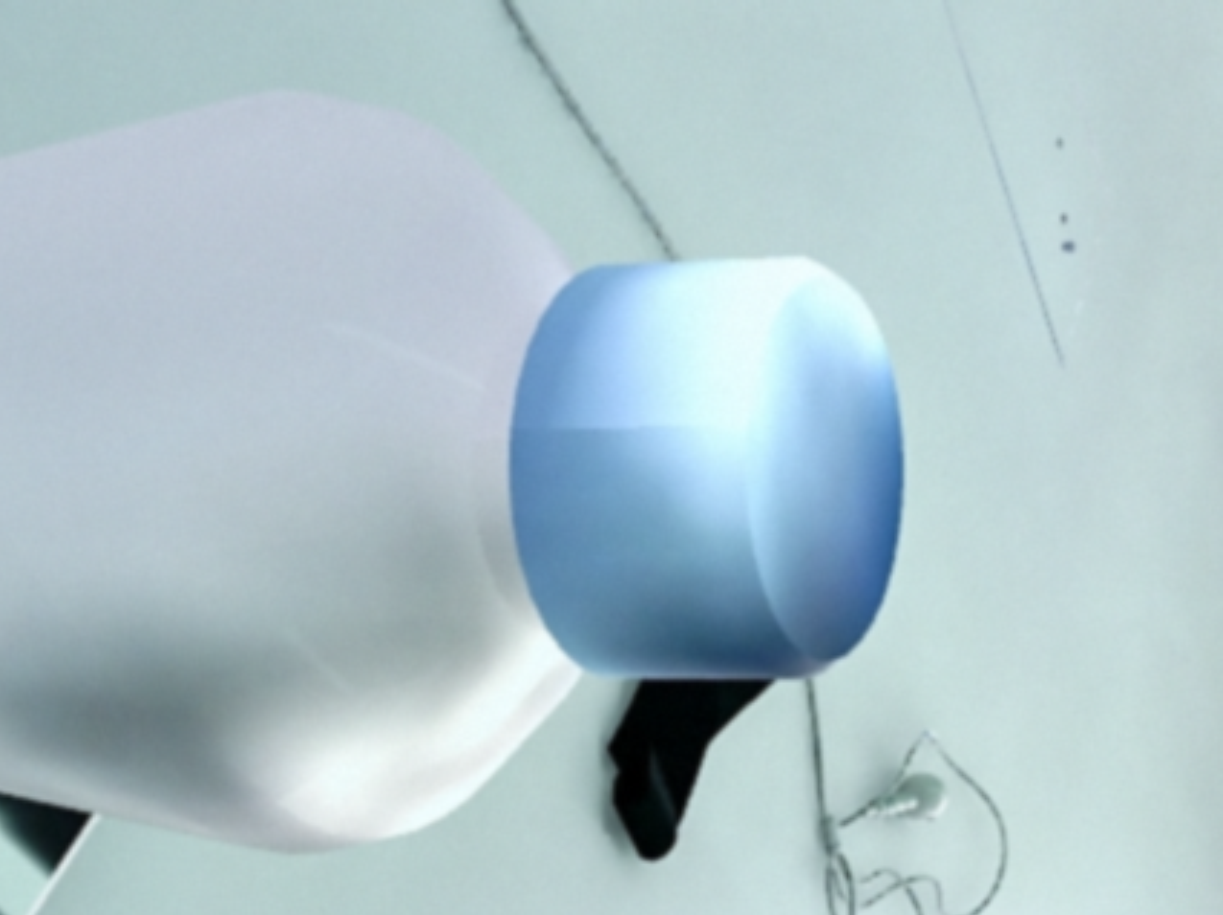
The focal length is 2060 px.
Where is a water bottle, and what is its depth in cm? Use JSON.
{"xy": [197, 444], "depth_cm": 15.0}
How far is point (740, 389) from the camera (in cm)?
14.3
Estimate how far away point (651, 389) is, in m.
0.145
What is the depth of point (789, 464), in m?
0.148
